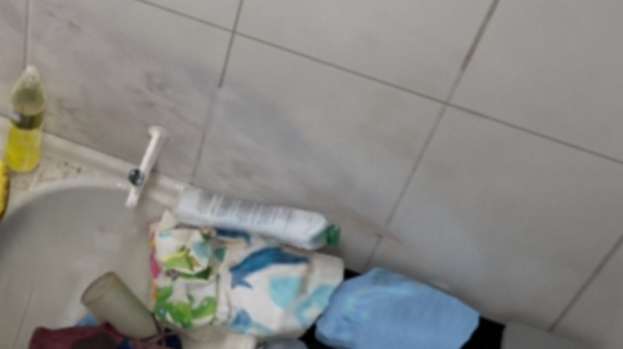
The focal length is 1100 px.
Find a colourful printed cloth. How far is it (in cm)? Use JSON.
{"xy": [246, 300], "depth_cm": 175.0}
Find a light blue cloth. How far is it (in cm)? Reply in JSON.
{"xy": [357, 318], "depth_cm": 176.6}
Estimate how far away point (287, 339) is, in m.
1.755
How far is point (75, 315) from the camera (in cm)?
193.6
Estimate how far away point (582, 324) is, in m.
1.821
